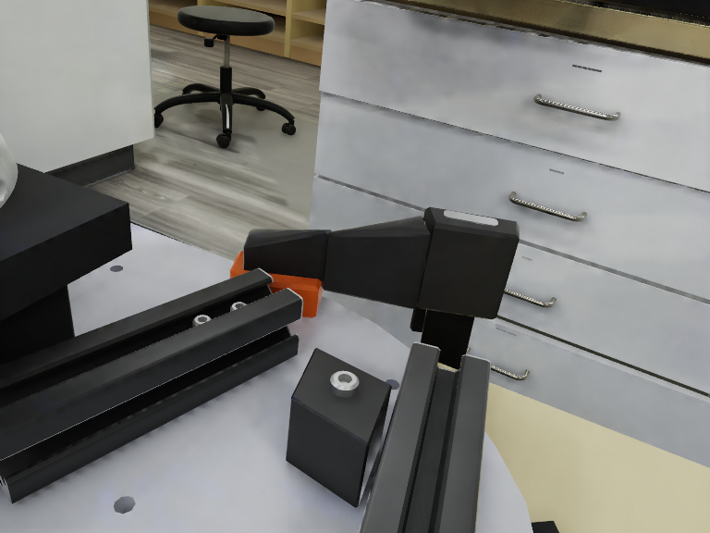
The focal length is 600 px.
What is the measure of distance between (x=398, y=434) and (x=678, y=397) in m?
0.85

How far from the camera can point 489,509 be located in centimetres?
16.8

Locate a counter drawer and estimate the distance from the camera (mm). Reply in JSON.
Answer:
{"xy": [651, 241], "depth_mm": 801}

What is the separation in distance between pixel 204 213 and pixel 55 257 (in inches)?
75.18

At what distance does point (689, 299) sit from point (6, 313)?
2.797ft

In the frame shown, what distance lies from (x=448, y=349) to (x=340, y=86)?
74.2cm

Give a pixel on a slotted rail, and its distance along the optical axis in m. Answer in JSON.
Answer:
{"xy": [151, 379], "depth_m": 0.167}

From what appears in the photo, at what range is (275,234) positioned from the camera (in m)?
0.23

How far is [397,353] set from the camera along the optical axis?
223 millimetres

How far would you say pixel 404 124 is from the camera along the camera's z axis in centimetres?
90.0

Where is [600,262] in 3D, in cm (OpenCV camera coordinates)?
(34.6, -0.6, 84.6)

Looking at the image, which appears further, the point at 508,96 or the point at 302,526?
the point at 508,96

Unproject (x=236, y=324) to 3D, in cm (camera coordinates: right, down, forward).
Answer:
(-3.7, 1.8, 18.5)

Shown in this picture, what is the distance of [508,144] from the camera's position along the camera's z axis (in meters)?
0.84

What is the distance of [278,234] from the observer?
0.749 ft

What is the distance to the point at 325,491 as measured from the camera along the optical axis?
16.7 cm

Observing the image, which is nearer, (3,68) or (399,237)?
(399,237)

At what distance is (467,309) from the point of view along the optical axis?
0.23m

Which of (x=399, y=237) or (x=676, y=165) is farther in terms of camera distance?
(x=676, y=165)
